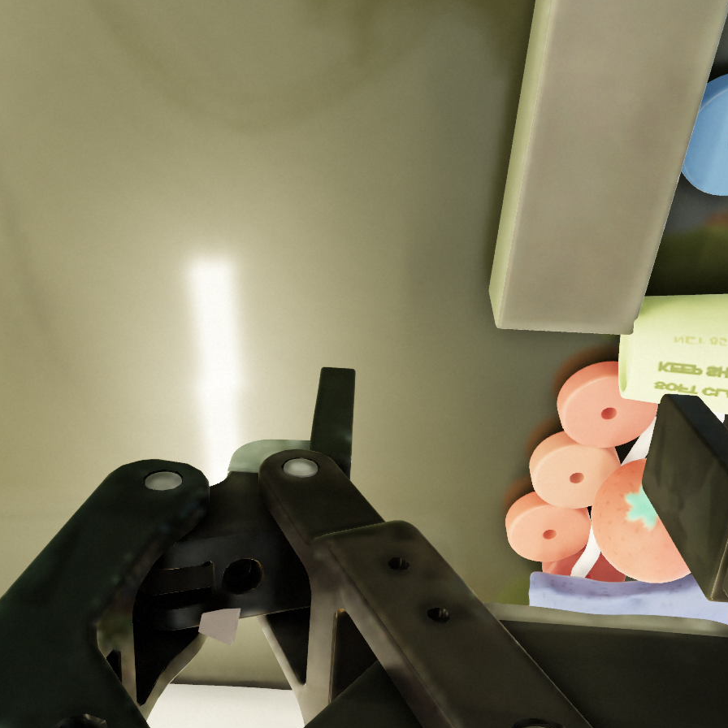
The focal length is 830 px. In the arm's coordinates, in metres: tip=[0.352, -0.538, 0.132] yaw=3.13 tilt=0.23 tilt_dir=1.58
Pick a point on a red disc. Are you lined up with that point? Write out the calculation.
Red disc: pixel (590, 396)
Where the gripper would land: (454, 165)
Error right in the picture ≈ 0.062 m
Error up in the picture ≈ -0.083 m
Picture right, in the arm's axes = (cos(yaw), sin(yaw)) = (cos(3.13), sin(3.13)) = (-1.000, 0.012)
Picture up, in the arm's axes = (-sin(yaw), cos(yaw)) = (-0.012, -1.000)
Move = error right × picture right + error up × picture up = 0.062 × (-1.000, 0.012) + (-0.083) × (-0.012, -1.000) = (-0.061, 0.084) m
Target = tip + move = (0.352, -0.538) + (-0.061, 0.084) = (0.291, -0.454) m
Distance to move = √((-0.061)² + 0.084²) = 0.104 m
Lined up (within 0.02 m)? 0.104 ≥ 0.02, so no
